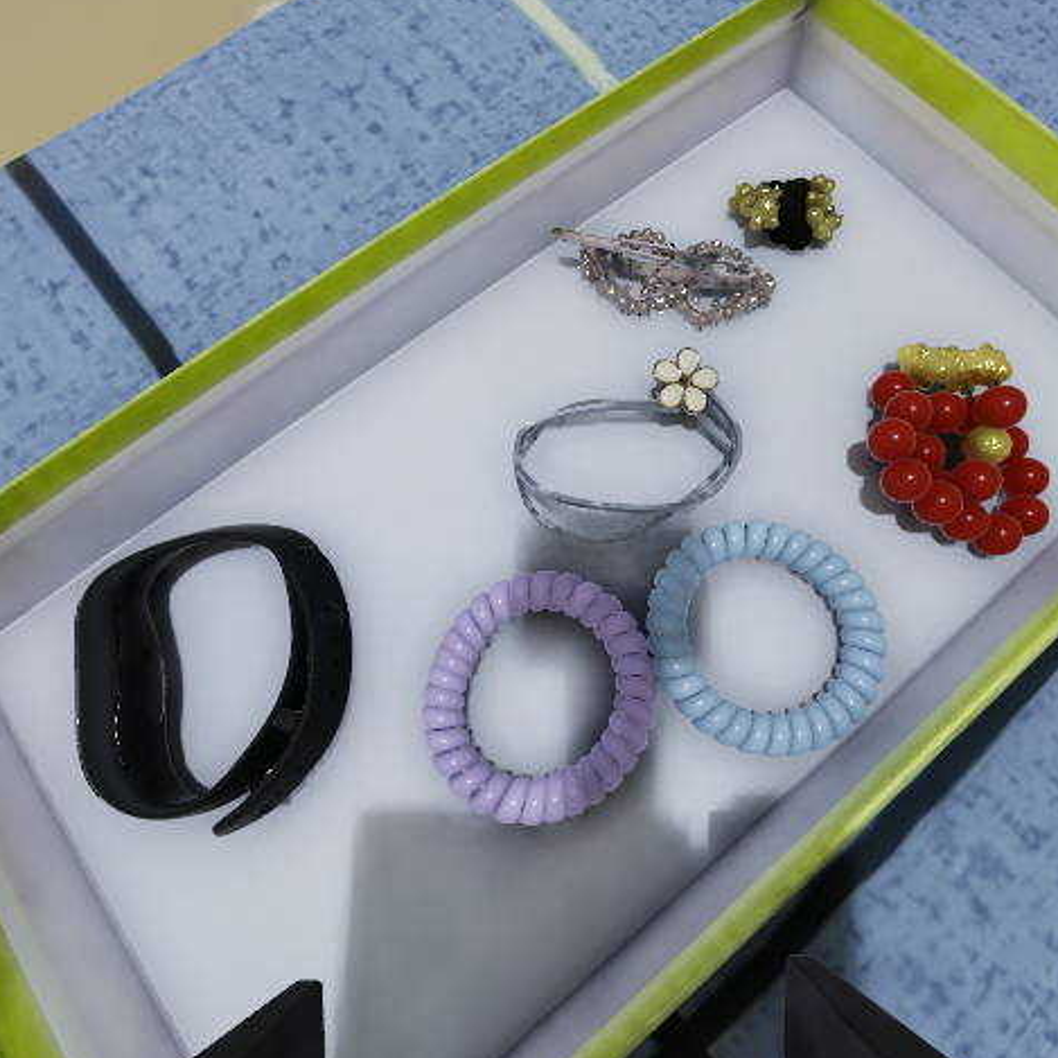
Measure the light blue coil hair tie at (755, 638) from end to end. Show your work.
True span ≈ 5.3 cm
Edge pixels: (647, 638), (883, 638)
Apparent span = 883 − 647 = 236 px
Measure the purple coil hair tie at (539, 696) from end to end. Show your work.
True span ≈ 5.5 cm
Edge pixels: (527, 825), (552, 571)
Apparent span = √((552 − 527)² + (825 − 571)²) = 255 px
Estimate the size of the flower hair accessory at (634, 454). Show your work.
True span ≈ 5.8 cm
Edge pixels: (526, 506), (730, 408)
Apparent span = √((730 − 526)² + (506 − 408)²) = 226 px
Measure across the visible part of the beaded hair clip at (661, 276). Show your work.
True span ≈ 5.3 cm
Edge pixels: (579, 263), (770, 295)
Apparent span = √((770 − 579)² + (295 − 263)²) = 194 px
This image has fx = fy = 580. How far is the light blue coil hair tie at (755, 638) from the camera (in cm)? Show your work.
Depth = focal length × true span ÷ apparent span = 580 × 5.3 ÷ 236 = 13.0 cm
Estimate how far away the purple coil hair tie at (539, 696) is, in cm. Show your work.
Depth = focal length × true span ÷ apparent span = 580 × 5.5 ÷ 255 = 12.5 cm
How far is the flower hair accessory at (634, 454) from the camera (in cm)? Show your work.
Depth = focal length × true span ÷ apparent span = 580 × 5.8 ÷ 226 = 14.9 cm
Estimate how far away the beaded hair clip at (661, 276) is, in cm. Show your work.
Depth = focal length × true span ÷ apparent span = 580 × 5.3 ÷ 194 = 15.8 cm
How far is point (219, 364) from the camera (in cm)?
13.1
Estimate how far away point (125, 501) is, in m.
0.140
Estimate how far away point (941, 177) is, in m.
0.163
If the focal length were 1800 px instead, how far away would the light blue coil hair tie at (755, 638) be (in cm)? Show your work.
Depth = focal length × true span ÷ apparent span = 1800 × 5.3 ÷ 236 = 40.4 cm
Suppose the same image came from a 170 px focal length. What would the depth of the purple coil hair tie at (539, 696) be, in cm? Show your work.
Depth = focal length × true span ÷ apparent span = 170 × 5.5 ÷ 255 = 3.7 cm
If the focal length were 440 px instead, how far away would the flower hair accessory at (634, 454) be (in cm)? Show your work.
Depth = focal length × true span ÷ apparent span = 440 × 5.8 ÷ 226 = 11.3 cm
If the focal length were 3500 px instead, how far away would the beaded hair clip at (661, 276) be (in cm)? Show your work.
Depth = focal length × true span ÷ apparent span = 3500 × 5.3 ÷ 194 = 95.6 cm
